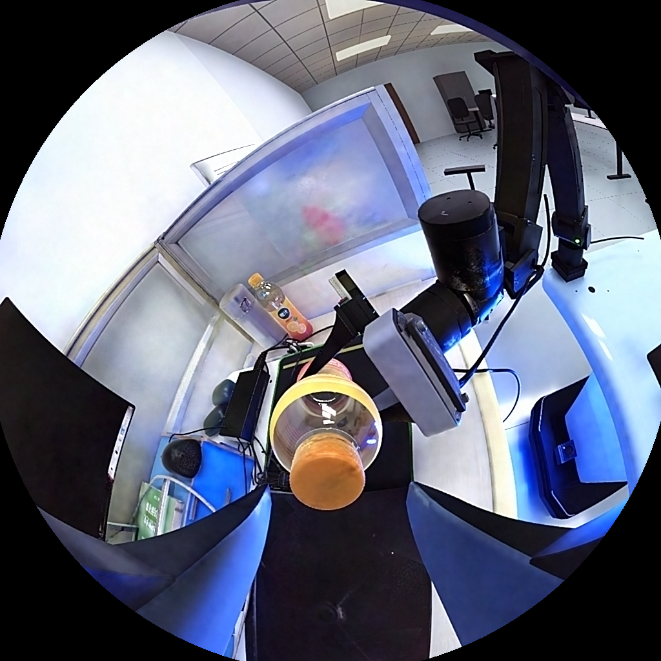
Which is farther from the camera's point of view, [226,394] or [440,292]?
[226,394]

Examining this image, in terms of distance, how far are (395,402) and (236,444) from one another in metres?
0.38

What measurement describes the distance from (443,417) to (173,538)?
0.12 meters

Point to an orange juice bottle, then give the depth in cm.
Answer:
(276, 301), 52.7 cm

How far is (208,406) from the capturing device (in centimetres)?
52.7

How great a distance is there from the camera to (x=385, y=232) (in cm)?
46.7

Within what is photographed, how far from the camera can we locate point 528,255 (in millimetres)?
158

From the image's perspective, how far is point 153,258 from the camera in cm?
47.3

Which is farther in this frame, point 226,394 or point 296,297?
point 296,297

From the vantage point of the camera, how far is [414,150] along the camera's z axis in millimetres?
325

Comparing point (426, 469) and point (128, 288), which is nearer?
point (426, 469)

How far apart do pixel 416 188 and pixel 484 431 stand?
44.3 centimetres

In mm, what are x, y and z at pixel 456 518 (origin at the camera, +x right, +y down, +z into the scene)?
(30, 45, 38)

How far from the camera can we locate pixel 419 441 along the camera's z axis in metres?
0.33

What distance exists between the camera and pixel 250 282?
499 millimetres

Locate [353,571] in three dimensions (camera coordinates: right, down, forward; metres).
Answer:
(0.026, 0.278, 0.170)

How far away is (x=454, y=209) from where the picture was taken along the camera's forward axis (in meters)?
0.14

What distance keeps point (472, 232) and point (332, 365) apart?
0.613 ft
